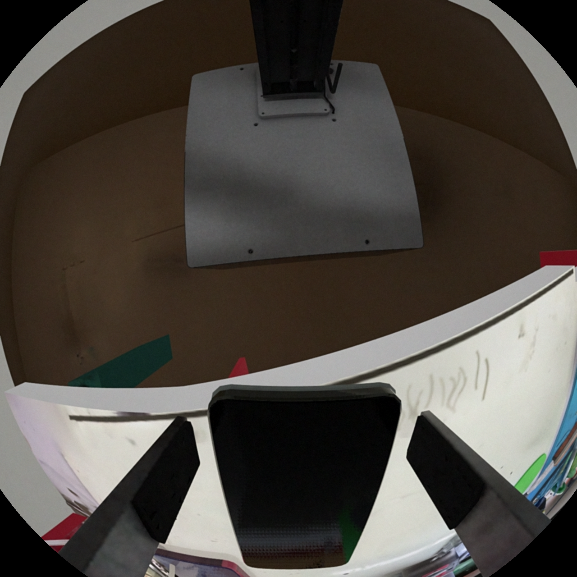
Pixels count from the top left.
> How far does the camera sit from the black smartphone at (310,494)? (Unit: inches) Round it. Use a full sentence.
From the viewpoint of this photo, the black smartphone at (310,494) is 3 in away.
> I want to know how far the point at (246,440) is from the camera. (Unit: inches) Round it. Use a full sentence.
The depth at the point at (246,440) is 3 in.
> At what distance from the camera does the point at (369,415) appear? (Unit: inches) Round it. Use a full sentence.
The z-distance from the camera to the point at (369,415) is 3 in.
